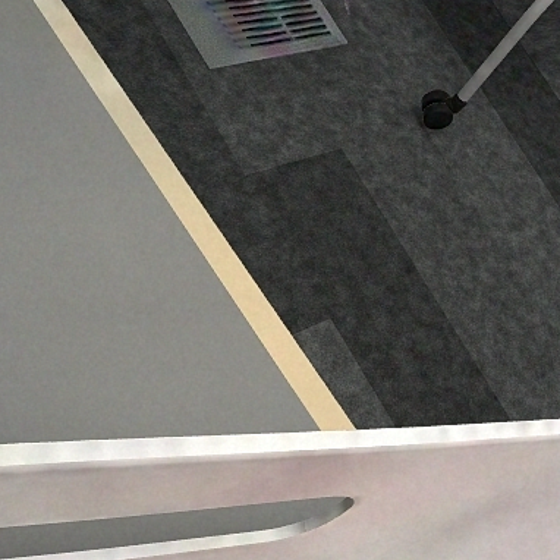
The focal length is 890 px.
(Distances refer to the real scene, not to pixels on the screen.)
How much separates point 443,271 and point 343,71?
401mm

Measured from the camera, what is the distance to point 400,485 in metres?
0.142

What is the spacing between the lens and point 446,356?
1.372m

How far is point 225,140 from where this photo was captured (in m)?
1.362

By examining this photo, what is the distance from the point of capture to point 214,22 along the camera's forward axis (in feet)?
4.811

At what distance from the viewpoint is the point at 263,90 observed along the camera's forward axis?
1.453 metres

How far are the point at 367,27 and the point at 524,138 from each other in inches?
14.70

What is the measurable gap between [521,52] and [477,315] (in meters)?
0.707

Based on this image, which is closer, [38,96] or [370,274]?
[38,96]

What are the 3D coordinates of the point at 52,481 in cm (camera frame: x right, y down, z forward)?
(-2.7, 2.4, 10.3)

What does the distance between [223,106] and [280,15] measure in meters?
0.261

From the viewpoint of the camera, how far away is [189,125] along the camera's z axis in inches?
52.84

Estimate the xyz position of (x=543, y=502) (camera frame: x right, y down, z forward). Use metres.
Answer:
(0.049, 0.041, 0.165)

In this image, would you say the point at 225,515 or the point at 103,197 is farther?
the point at 103,197

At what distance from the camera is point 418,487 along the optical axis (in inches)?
5.74

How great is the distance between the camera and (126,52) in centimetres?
135.0

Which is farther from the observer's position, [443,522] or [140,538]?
[140,538]
